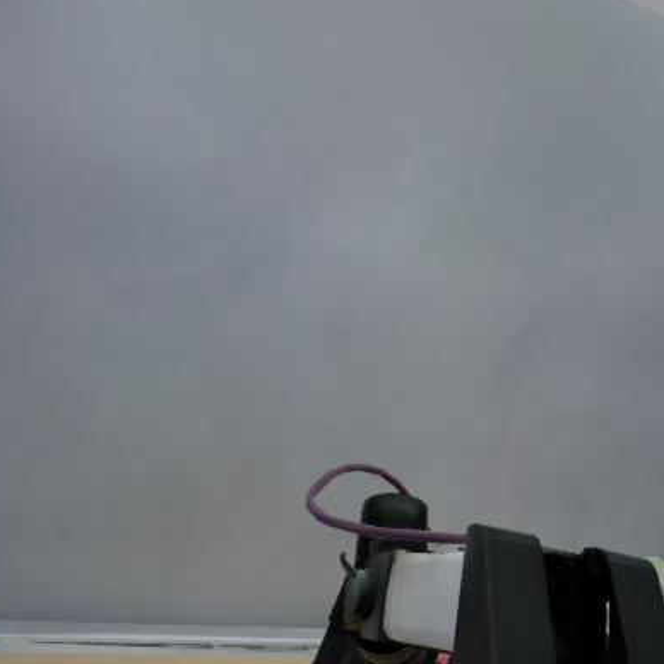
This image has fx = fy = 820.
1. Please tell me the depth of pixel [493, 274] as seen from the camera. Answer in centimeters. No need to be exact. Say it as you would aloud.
one hundred seven centimetres
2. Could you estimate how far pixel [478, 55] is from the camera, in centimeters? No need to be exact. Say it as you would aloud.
ninety-eight centimetres
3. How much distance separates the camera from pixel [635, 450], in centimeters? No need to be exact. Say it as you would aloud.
one hundred twenty-three centimetres
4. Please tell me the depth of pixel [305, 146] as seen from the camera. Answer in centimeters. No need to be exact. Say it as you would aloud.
ninety-five centimetres
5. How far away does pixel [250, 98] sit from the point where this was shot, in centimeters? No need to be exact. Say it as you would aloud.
ninety-two centimetres
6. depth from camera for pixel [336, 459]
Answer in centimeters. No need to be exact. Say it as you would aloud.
one hundred seven centimetres
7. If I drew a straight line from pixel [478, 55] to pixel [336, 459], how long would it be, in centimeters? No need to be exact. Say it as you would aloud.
fifty-four centimetres
